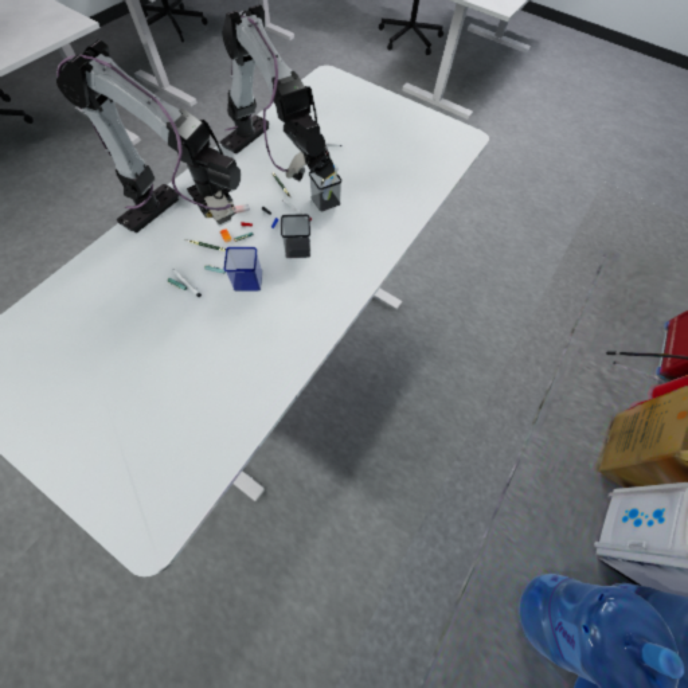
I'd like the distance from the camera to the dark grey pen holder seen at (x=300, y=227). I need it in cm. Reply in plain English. It's about 110 centimeters away.
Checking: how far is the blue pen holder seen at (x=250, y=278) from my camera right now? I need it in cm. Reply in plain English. The depth is 100 centimeters.
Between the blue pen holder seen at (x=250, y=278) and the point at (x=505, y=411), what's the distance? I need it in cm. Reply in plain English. They're about 159 centimeters apart.
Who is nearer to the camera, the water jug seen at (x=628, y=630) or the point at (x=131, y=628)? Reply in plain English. the water jug seen at (x=628, y=630)
